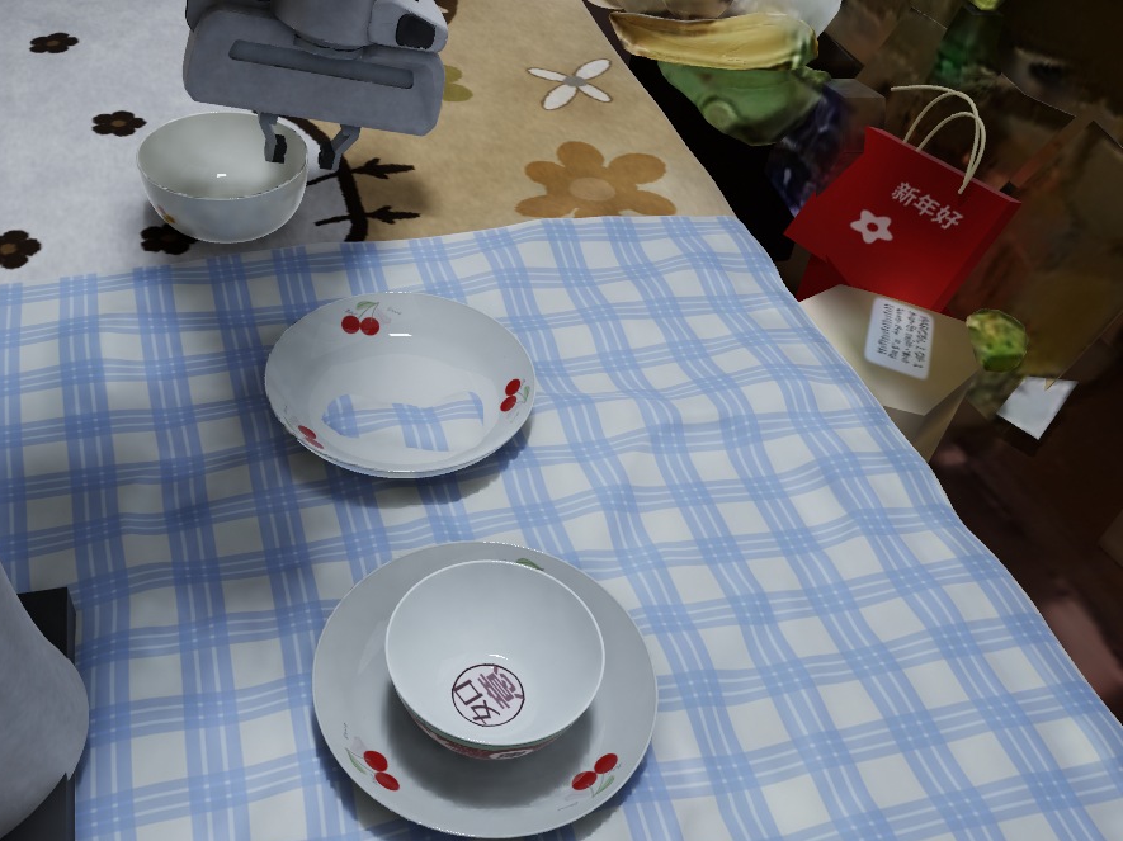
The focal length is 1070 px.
### will need to grip the red patterned bowl at (475, 695), how wide is it
Give it in cm. No need to be exact.
11

### how far is it the white cherry plate at (334, 339) to the red patterned bowl at (475, 695)
Give it in cm. No need to be exact.
32

